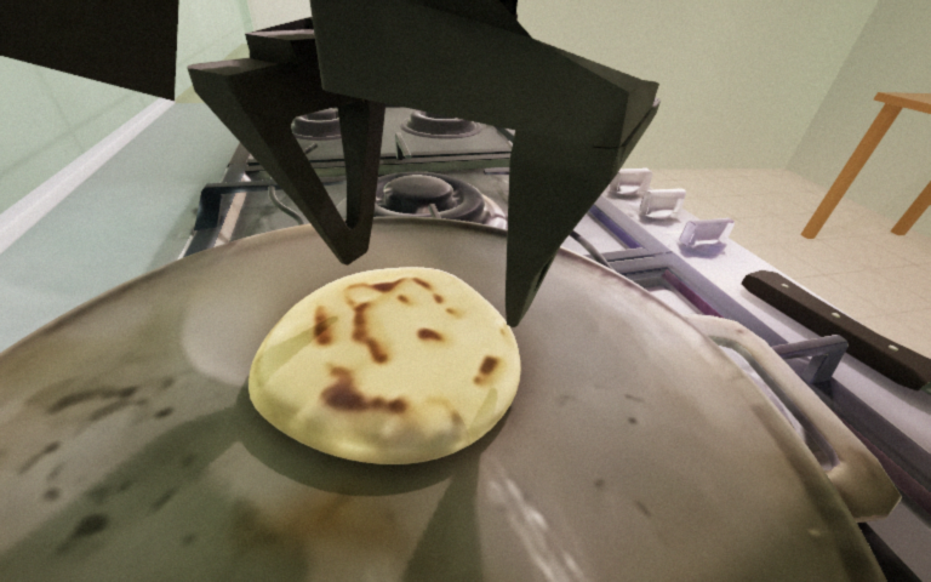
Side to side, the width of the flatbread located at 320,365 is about 0.103 meters.
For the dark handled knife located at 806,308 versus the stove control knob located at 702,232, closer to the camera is the dark handled knife.
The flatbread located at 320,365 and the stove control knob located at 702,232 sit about 0.332 meters from each other.
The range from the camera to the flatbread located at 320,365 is 0.148 meters.
